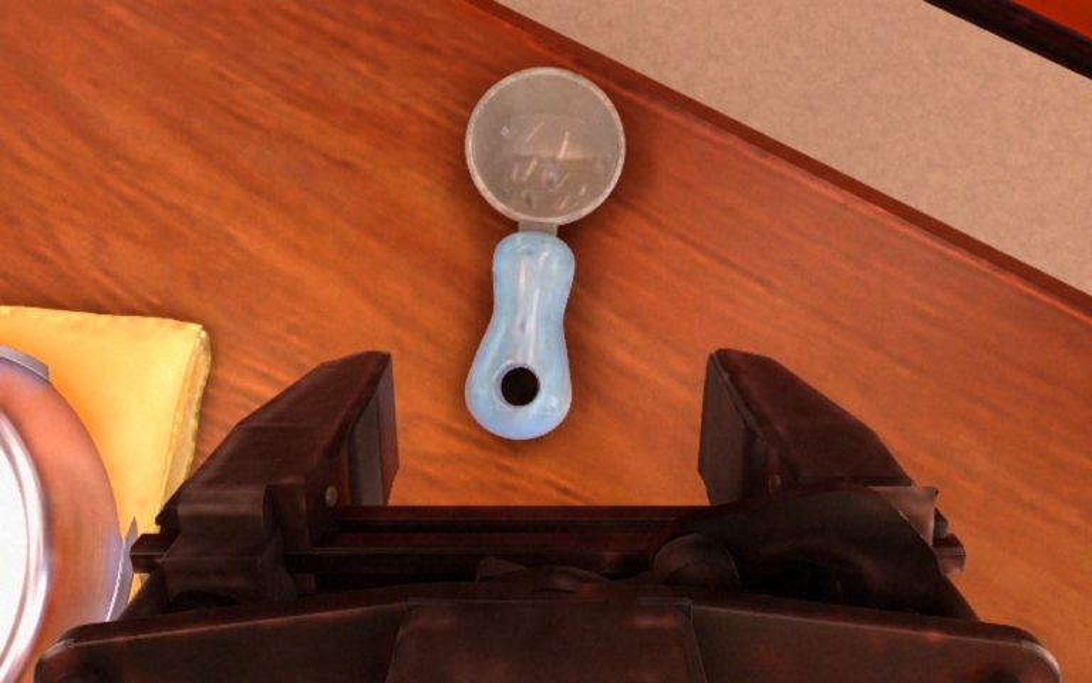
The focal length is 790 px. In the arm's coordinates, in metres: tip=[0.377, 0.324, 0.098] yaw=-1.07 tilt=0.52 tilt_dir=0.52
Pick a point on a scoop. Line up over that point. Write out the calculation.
Scoop: at (565, 168)
Going straight down, the gripper lands at: (549, 423)
Error right in the image ≈ 0.003 m
Error up in the image ≈ 0.064 m
Image right, in the arm's axes = (cos(yaw), sin(yaw)) = (cos(-1.07), sin(-1.07)) = (0.480, -0.877)
Image up, in the arm's axes = (-sin(yaw), cos(yaw)) = (0.877, 0.480)
Move = error right · image right + error up · image up = 0.003 · (0.480, -0.877) + 0.064 · (0.877, 0.480) = (0.058, 0.028) m
Goal = tip + move = (0.377, 0.324) + (0.058, 0.028) = (0.435, 0.352) m
Length of the move = √(0.058² + 0.028²) = 0.064 m
Lined up to begin with (within 0.02 m)? 0.064 ≥ 0.02, so no
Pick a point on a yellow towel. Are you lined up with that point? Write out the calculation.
Yellow towel: at (150, 363)
Going straight down, the gripper lands at: (549, 423)
Error right in the image ≈ -0.093 m
Error up in the image ≈ 0.015 m
Image right, in the arm's axes = (cos(yaw), sin(yaw)) = (cos(-1.07), sin(-1.07)) = (0.480, -0.877)
Image up, in the arm's axes = (-sin(yaw), cos(yaw)) = (0.877, 0.480)
Move = error right · image right + error up · image up = -0.093 · (0.480, -0.877) + 0.015 · (0.877, 0.480) = (-0.031, 0.089) m
Goal = tip + move = (0.377, 0.324) + (-0.031, 0.089) = (0.346, 0.413) m
Length of the move = √((-0.031)² + 0.089²) = 0.094 m
Lined up (within 0.02 m)? 0.094 ≥ 0.02, so no
